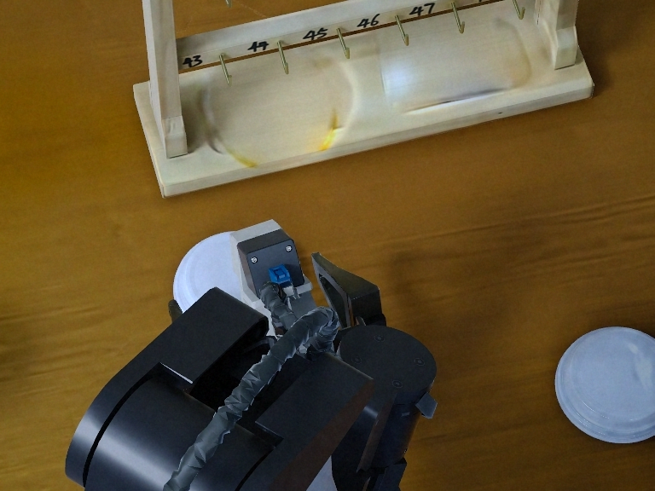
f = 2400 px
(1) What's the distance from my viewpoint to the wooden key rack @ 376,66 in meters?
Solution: From the viewpoint of this photo, the wooden key rack @ 376,66 is 1.65 m away.
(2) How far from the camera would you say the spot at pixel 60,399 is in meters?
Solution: The z-distance from the camera to the spot at pixel 60,399 is 1.54 m.
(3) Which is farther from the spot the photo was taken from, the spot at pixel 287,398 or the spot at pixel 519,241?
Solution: Of the spot at pixel 287,398 and the spot at pixel 519,241, the more remote from the camera is the spot at pixel 519,241.
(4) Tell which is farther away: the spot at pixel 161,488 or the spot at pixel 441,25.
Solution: For the spot at pixel 161,488 versus the spot at pixel 441,25, the deeper object is the spot at pixel 441,25.
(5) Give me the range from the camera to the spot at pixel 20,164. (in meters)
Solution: The camera sees the spot at pixel 20,164 at a depth of 1.63 m.
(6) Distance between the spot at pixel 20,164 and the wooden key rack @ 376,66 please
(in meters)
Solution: A straight line from the spot at pixel 20,164 to the wooden key rack @ 376,66 would be 0.25 m long.
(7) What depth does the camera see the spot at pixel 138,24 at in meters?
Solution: From the viewpoint of this photo, the spot at pixel 138,24 is 1.69 m away.
